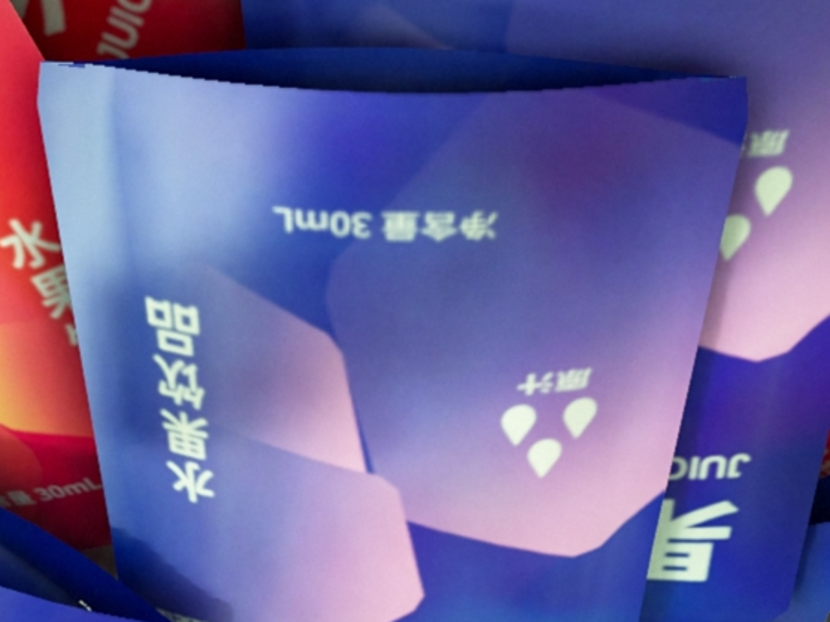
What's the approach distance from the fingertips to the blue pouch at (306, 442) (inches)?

0.7 in

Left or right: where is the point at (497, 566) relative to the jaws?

Right

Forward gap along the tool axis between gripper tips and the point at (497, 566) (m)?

0.016 m

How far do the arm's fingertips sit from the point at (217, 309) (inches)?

1.3 in

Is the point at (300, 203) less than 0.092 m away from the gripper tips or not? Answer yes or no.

Yes

